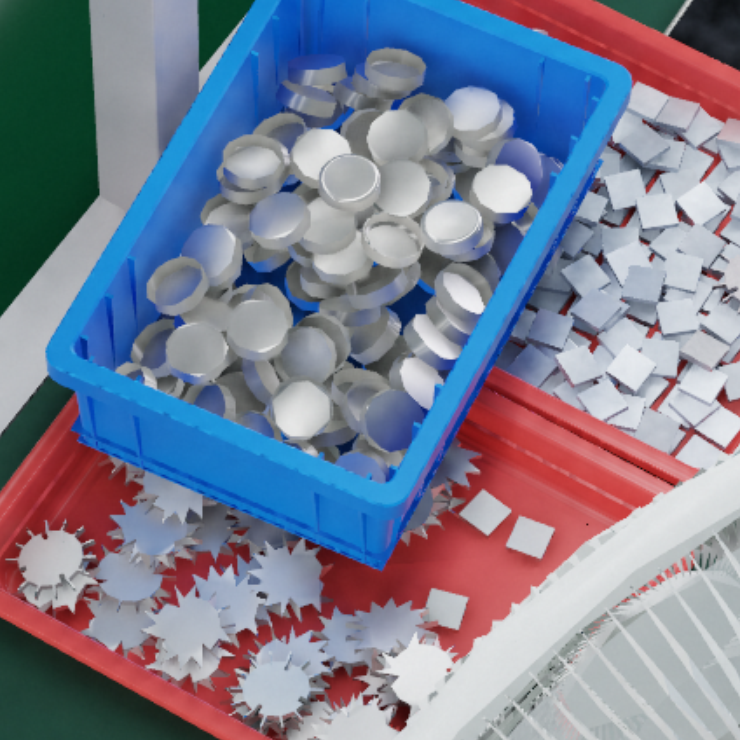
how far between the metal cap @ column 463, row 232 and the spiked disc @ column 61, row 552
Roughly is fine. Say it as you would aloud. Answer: Twenty-six centimetres
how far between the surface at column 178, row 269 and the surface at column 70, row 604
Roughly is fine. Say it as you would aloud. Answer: Eighteen centimetres
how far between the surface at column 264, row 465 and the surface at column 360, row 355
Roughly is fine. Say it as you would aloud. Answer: Thirteen centimetres
